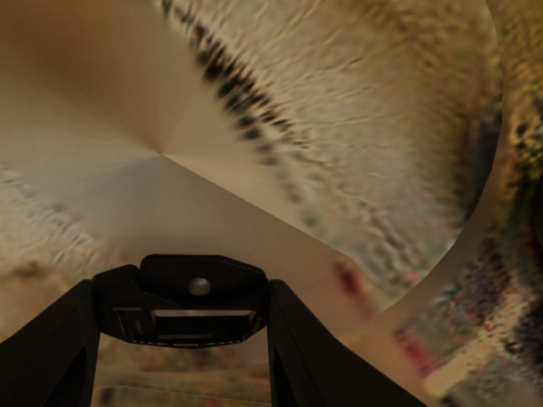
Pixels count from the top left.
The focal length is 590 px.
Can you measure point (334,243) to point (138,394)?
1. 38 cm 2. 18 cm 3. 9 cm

3

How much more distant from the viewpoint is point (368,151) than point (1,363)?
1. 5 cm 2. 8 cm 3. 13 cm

1

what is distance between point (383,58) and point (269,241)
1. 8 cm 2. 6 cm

2

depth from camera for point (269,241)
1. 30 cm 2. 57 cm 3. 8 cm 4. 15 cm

4

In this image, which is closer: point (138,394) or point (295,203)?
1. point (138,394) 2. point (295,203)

2

